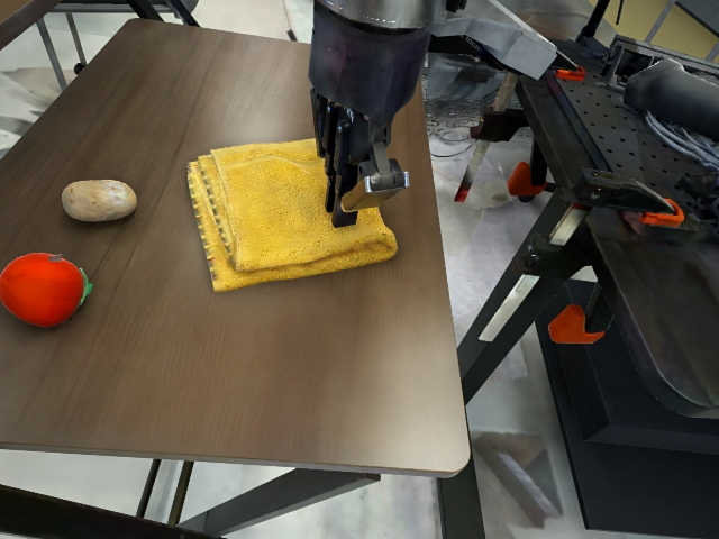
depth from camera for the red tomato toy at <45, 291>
30.2 centimetres
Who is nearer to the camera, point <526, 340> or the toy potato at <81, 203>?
the toy potato at <81, 203>
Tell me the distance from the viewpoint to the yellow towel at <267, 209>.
41.6 centimetres
